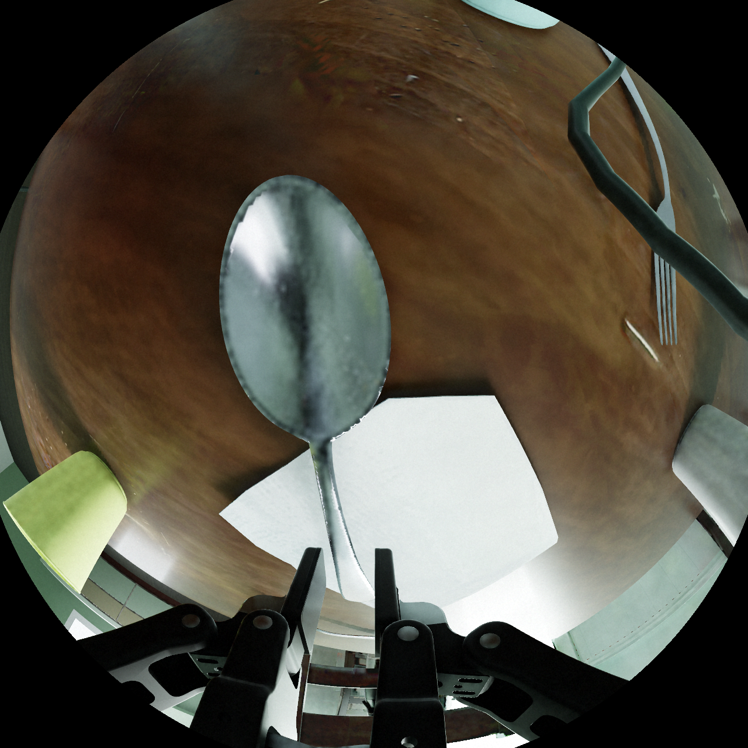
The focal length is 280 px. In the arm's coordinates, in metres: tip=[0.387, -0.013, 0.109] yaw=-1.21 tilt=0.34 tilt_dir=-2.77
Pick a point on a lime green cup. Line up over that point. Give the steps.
Lime green cup: at (93, 492)
Spot straight below the gripper: (353, 506)
Error right in the picture: about -0.170 m
Error up in the picture: about -0.006 m, after correcting for the viewing angle (in raw pixels, the point is above the landing spot)
Picture right, in the arm's axes = (cos(yaw), sin(yaw)) = (cos(-1.21), sin(-1.21)) = (0.353, -0.936)
Picture up, in the arm's axes = (-sin(yaw), cos(yaw)) = (0.936, 0.353)
Move = error right * picture right + error up * picture up = -0.170 * (0.353, -0.936) + (-0.006) * (0.936, 0.353) = (-0.066, 0.157) m
Target = tip + move = (0.387, -0.013) + (-0.066, 0.157) = (0.321, 0.144) m
Distance to move = sqrt((-0.066)^2 + 0.157^2) = 0.170 m
Lined up already (within 0.02 m)? 0.170 >= 0.02, so no
